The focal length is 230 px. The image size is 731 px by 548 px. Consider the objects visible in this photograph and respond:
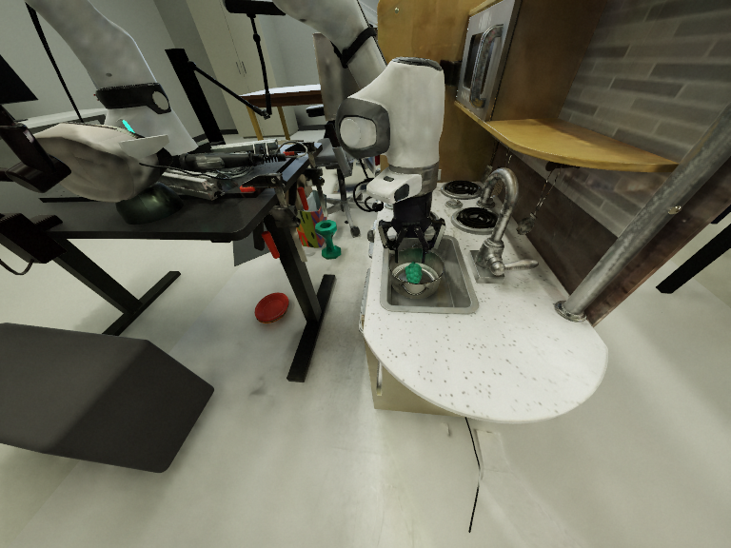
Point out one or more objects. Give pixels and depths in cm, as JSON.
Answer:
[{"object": "microwave door", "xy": [484, 53], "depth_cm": 40.0}, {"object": "green stand", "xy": [329, 230], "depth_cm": 132.0}, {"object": "red plate", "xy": [265, 309], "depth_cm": 116.4}, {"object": "tap spout", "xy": [501, 225], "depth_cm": 41.3}]

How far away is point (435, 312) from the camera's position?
16.45 inches

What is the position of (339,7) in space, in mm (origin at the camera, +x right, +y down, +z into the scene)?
(-40, -409, 345)

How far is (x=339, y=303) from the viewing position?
1185 millimetres

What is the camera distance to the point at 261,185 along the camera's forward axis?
0.51m

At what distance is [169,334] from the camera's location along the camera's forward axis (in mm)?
1120

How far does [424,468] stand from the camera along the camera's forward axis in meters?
0.69

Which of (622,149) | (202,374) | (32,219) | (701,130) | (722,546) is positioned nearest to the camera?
(701,130)

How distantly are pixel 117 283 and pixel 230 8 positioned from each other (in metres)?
1.26

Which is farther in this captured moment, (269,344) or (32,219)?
(269,344)

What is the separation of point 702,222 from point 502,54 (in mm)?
369

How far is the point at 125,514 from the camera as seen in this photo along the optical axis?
26.11 inches

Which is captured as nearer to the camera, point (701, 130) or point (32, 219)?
point (701, 130)

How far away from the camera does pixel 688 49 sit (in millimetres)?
240

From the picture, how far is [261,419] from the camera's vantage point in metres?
0.82

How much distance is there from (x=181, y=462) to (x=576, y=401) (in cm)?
108.9

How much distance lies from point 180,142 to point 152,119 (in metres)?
0.06

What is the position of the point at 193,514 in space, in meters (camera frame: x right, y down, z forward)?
(-0.497, 0.695, 0.653)
